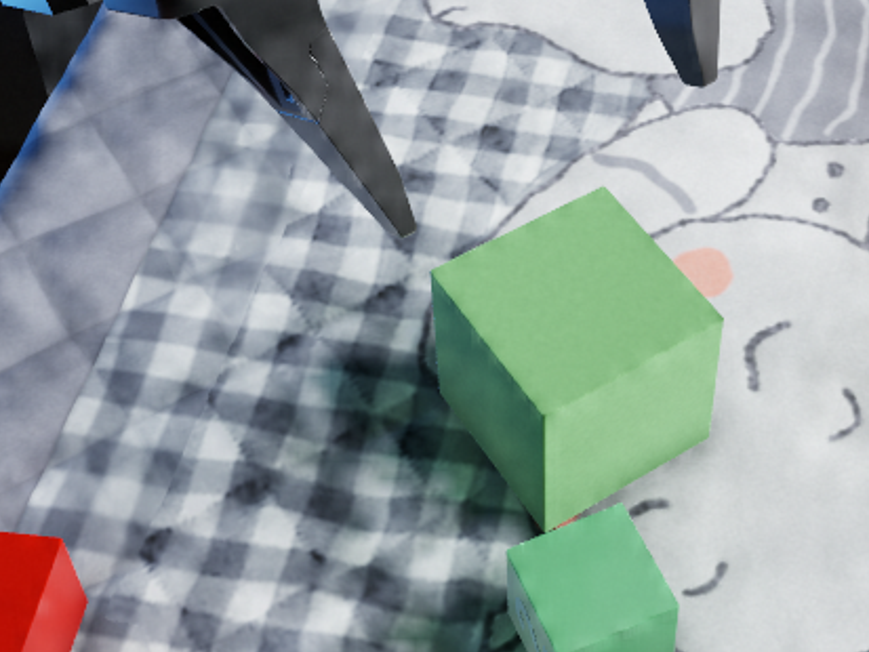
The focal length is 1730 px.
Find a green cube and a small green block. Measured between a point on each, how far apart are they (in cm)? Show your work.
Green cube: pixel (602, 339), depth ≈ 39.2 cm
Small green block: pixel (602, 627), depth ≈ 36.7 cm
Offset across the image ≈ 5.9 cm
Depth offset = 39.2 − 36.7 = 2.5 cm
Distance = √(offset across the image² + depth offset²) = √(5.9² + 2.5²) = 6.4 cm
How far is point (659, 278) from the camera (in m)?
0.404
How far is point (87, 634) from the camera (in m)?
0.393
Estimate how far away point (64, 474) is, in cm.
42.1
